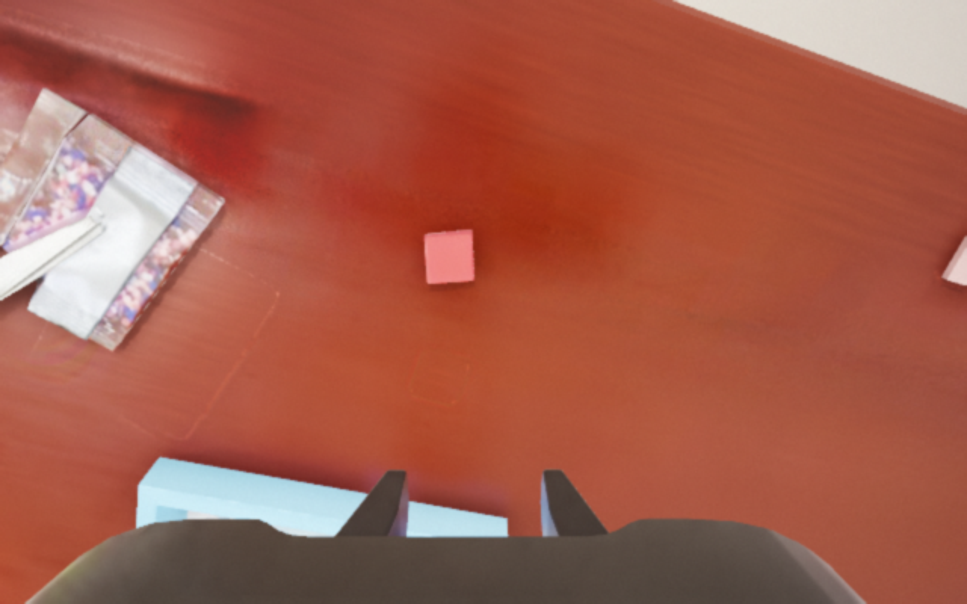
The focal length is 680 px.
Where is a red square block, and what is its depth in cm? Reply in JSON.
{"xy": [446, 251], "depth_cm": 23.1}
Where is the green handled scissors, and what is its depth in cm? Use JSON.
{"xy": [24, 258], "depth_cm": 22.4}
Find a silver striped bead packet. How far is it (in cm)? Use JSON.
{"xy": [76, 299], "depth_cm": 23.3}
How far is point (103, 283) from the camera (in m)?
0.23
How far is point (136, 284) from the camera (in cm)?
23.3
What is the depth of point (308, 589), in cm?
3.0
